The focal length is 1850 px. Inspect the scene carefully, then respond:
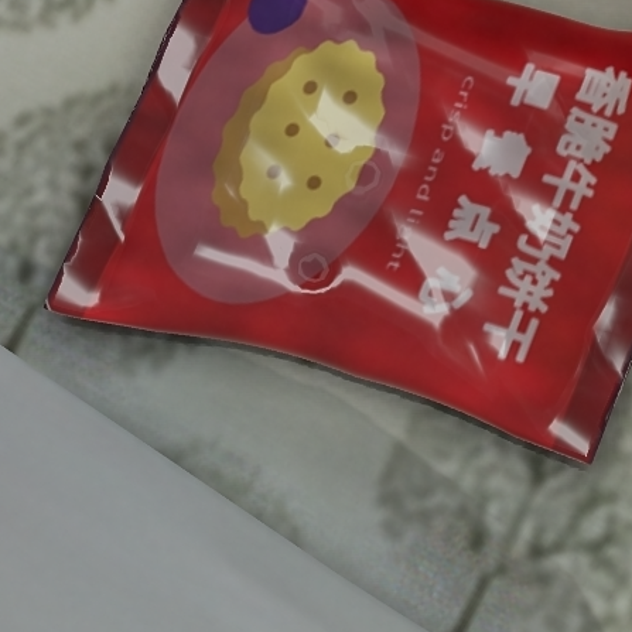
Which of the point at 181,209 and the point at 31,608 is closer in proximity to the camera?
the point at 31,608

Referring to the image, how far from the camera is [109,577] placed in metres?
0.213

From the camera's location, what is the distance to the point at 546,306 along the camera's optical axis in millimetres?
304

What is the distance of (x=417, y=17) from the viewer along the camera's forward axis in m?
0.312

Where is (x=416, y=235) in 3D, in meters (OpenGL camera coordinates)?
(0.017, 0.013, -0.303)

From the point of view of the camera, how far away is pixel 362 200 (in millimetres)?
306

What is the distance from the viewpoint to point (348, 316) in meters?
0.303

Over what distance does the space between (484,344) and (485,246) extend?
1.6cm

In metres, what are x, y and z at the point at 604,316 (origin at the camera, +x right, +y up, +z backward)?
(0.048, 0.000, -0.307)

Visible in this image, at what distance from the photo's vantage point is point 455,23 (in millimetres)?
311

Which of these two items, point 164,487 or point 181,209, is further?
point 181,209

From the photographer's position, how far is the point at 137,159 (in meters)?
0.314

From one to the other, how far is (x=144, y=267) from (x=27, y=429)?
50mm

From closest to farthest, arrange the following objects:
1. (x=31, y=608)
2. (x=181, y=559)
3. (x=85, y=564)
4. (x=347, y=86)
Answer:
(x=31, y=608), (x=85, y=564), (x=181, y=559), (x=347, y=86)

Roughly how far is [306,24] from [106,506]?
100mm

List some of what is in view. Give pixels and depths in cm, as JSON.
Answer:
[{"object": "red cookie packet", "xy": [399, 181], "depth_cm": 30.5}]

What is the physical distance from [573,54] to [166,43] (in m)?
0.070

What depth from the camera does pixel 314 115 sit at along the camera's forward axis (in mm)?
308
